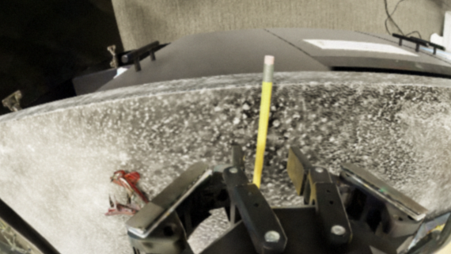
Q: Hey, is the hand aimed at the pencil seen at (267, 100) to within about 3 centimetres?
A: Nope.
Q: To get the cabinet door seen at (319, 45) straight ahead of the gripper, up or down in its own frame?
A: To aim directly at the cabinet door seen at (319, 45), the end effector must shift, in its own frame, up.
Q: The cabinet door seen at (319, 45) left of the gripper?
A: Nope.
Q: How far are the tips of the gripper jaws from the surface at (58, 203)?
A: 31.0 centimetres.
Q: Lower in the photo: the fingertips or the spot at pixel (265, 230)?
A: In the photo, the spot at pixel (265, 230) appears lower than the fingertips.
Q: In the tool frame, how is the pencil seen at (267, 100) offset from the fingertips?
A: Go 0.1 centimetres right, 4.2 centimetres up and 1.2 centimetres forward.
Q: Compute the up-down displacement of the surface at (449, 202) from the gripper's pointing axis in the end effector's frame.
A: Roughly 13.7 centimetres down.
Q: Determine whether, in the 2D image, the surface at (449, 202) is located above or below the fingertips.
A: In the 2D image, the surface at (449, 202) is below the fingertips.
